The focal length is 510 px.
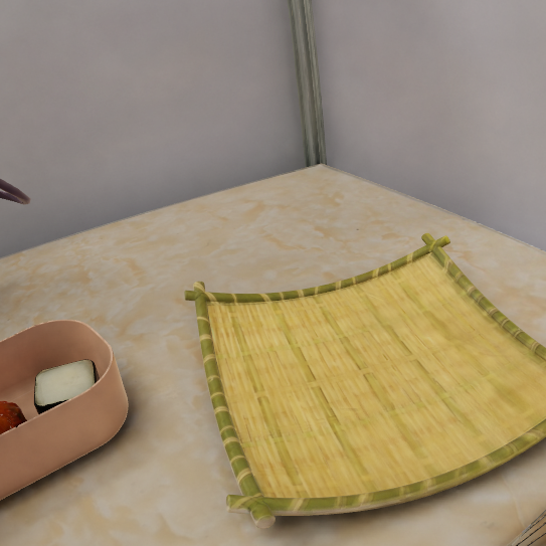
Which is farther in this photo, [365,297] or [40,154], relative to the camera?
[40,154]

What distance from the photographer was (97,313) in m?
0.435

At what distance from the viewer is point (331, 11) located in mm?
656

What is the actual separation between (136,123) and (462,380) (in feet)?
1.795

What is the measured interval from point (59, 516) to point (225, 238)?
13.98 inches

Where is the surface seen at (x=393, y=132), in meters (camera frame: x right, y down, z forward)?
(0.158, -0.182, 0.640)

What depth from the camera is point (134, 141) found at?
67.5 centimetres

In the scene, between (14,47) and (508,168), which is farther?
(14,47)

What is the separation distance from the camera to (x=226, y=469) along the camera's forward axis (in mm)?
271

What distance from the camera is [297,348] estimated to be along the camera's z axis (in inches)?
13.84

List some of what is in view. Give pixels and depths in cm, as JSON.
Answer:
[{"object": "yellow bamboo mat", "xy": [438, 374], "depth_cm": 31.1}]

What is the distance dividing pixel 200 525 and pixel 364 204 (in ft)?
1.435

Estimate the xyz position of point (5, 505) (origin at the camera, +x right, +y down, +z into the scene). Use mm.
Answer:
(-153, 135, 248)

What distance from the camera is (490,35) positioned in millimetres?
453

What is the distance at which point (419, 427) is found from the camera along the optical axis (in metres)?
0.273

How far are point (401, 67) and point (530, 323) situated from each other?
36.9cm

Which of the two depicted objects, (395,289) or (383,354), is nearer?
(383,354)

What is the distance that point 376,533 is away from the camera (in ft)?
0.734
